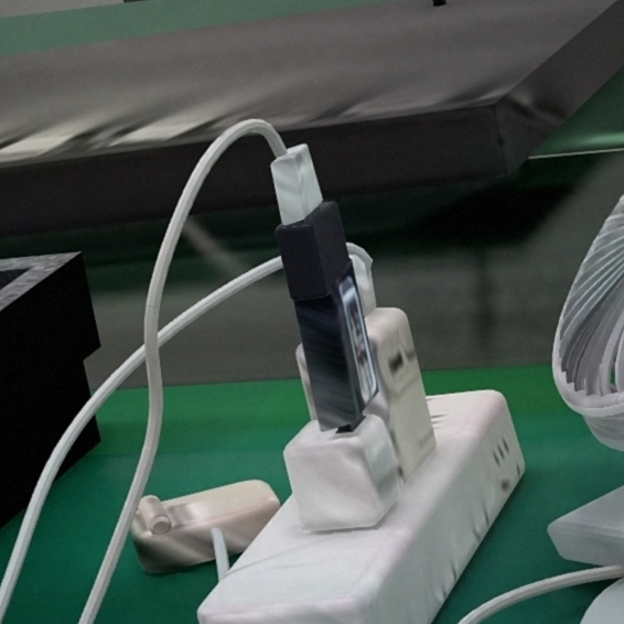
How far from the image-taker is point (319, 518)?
0.96m

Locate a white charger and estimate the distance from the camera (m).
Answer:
(337, 494), 0.958 m

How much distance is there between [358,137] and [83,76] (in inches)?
12.49

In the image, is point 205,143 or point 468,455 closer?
point 468,455

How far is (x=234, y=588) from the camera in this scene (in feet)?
3.07

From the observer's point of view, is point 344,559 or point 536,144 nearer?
point 344,559

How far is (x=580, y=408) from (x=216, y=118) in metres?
0.68

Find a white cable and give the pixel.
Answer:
(146, 455)

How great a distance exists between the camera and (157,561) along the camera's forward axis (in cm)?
105.0

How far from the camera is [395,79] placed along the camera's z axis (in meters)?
1.61

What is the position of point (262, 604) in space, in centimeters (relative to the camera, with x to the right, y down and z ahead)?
(-1.5, 8.6, 91.8)

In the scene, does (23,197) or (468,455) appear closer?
(468,455)

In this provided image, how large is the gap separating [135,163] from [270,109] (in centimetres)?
8.0

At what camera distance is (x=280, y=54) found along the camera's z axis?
1.74 metres

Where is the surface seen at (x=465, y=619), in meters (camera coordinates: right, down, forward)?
(0.045, 0.090, 0.913)

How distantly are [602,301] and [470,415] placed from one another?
0.10 m

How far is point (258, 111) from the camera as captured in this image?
1594 millimetres

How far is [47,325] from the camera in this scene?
3.807ft

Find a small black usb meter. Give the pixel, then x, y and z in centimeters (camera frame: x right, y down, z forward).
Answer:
(322,234), at (0.3, -2.4, 94.2)

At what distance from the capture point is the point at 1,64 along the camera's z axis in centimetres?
189.3
